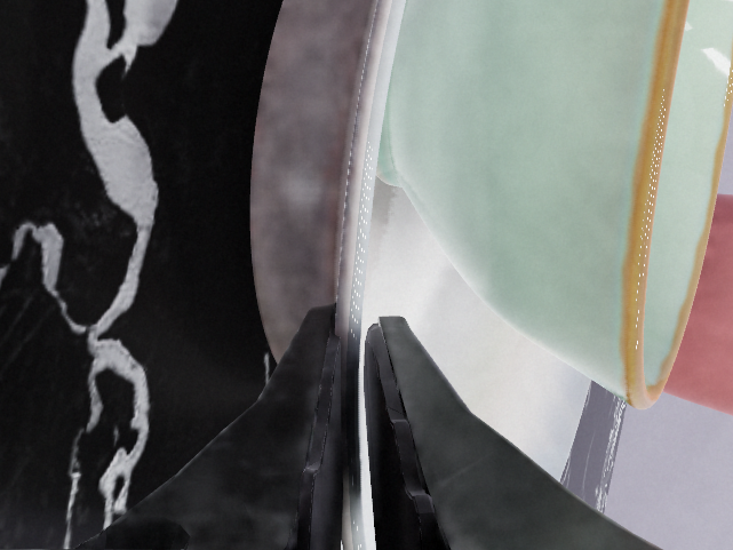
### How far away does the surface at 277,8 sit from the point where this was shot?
202 mm.

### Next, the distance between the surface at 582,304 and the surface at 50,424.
89 mm.

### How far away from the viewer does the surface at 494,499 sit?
87 mm.

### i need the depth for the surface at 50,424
169 mm.

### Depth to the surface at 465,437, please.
101 mm.

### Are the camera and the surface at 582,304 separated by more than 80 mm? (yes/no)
Yes.

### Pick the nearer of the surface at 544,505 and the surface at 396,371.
The surface at 544,505.

